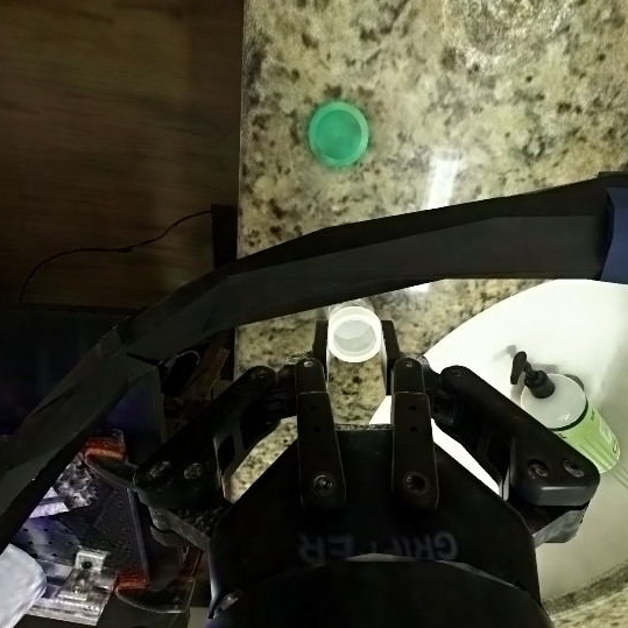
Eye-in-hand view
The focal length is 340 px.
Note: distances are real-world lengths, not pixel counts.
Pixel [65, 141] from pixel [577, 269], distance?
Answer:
49.9 in
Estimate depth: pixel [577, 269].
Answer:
0.8 in
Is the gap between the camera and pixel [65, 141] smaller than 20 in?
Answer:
no
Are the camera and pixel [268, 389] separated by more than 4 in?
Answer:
yes
